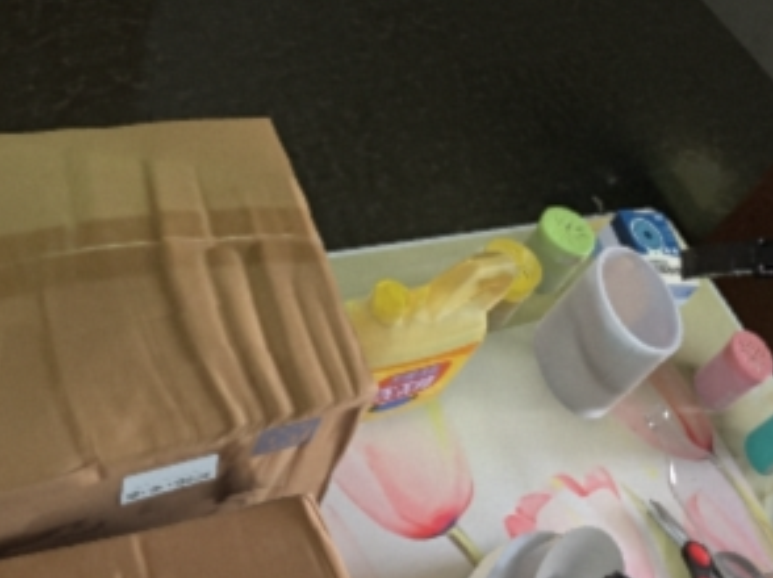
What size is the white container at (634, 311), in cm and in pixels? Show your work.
Real size ≈ 15.9 cm
Opposite edges: (549, 389), (662, 277)
Size in the image = √((662 - 549)² + (389 - 277)²) = 159 px
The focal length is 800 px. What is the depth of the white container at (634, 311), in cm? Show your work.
Distance = focal length × real size / size in the image = 800 × 15.9 / 159 = 80.0 cm
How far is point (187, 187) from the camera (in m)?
0.49
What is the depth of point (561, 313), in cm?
78.4
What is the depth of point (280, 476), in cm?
49.2
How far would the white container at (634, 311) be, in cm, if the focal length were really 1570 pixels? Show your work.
Distance = focal length × real size / size in the image = 1570 × 15.9 / 159 = 157.0 cm
